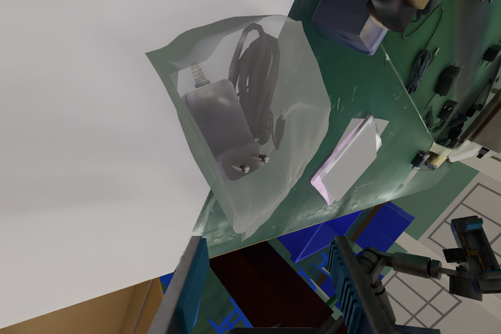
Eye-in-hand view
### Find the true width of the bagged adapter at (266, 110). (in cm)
11.4

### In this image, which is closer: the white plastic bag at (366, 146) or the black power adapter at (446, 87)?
white plastic bag

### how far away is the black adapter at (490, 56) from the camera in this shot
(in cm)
75.9

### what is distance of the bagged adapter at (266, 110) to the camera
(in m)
0.145

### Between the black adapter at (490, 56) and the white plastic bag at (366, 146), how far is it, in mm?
706

